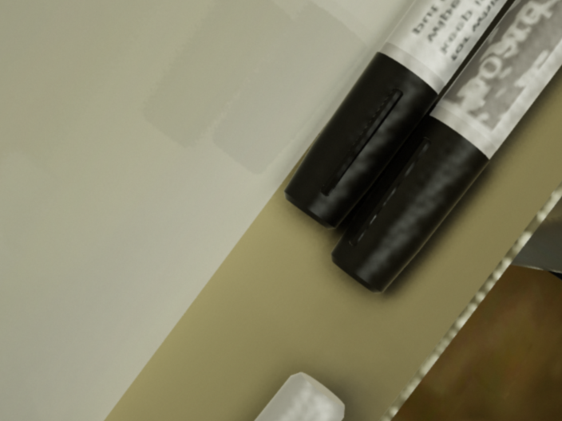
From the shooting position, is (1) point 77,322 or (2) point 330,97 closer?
(1) point 77,322

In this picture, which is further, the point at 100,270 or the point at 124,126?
the point at 100,270

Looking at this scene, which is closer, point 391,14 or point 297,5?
point 297,5

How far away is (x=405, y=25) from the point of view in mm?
275

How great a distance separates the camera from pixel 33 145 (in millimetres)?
160

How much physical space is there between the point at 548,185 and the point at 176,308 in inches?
3.70

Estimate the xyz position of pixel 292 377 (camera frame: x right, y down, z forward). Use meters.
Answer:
(0.002, 0.036, 0.254)

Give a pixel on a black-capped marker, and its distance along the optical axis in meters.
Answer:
(480, 107), 0.268 meters

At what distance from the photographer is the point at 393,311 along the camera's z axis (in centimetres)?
28.5

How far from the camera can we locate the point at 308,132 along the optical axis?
28.3 centimetres

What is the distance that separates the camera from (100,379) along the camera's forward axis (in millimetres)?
268

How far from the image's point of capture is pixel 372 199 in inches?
10.77

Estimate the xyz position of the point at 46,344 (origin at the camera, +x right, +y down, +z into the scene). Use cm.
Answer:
(-4.3, 2.5, 21.9)

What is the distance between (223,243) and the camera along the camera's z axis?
283 mm

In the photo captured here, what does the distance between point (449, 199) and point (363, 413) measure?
56 mm

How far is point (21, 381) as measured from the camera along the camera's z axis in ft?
0.723
